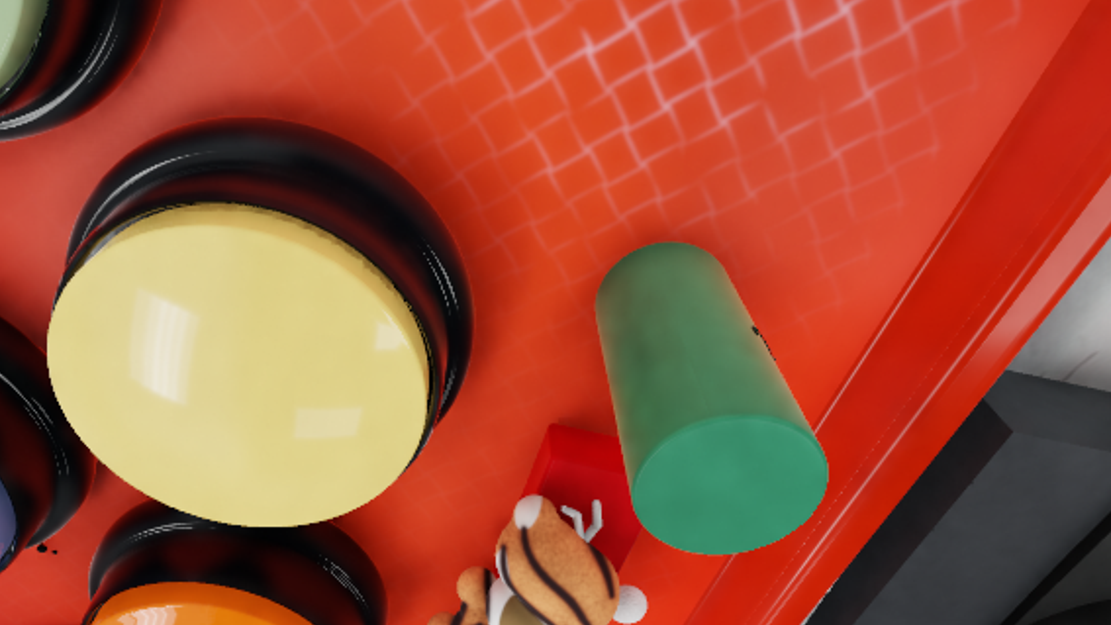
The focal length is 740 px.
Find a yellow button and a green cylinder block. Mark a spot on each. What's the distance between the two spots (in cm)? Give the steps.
Yellow button: pixel (204, 304), depth ≈ 12.3 cm
Green cylinder block: pixel (716, 449), depth ≈ 10.7 cm
Gap across the image ≈ 8.3 cm
Depth gap = 12.3 - 10.7 = 1.6 cm
Distance = sqrt(gap across the image^2 + depth gap^2) = sqrt(8.3^2 + 1.6^2) = 8.5 cm
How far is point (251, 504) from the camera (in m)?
0.151
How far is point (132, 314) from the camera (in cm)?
12.5
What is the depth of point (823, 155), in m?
0.141
